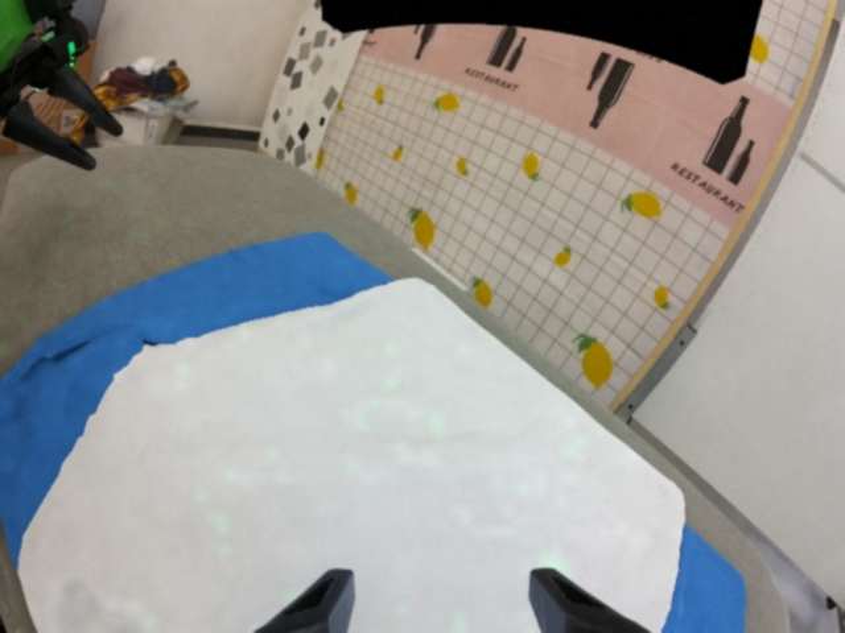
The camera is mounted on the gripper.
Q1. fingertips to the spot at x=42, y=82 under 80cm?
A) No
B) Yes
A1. B)

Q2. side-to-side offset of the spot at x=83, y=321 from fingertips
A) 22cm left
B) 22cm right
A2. A)

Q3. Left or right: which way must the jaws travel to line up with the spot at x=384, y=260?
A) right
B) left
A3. B)

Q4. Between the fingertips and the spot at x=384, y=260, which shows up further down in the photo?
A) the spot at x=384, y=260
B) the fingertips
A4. B)

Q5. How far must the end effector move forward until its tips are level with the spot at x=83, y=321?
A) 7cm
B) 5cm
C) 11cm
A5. C)

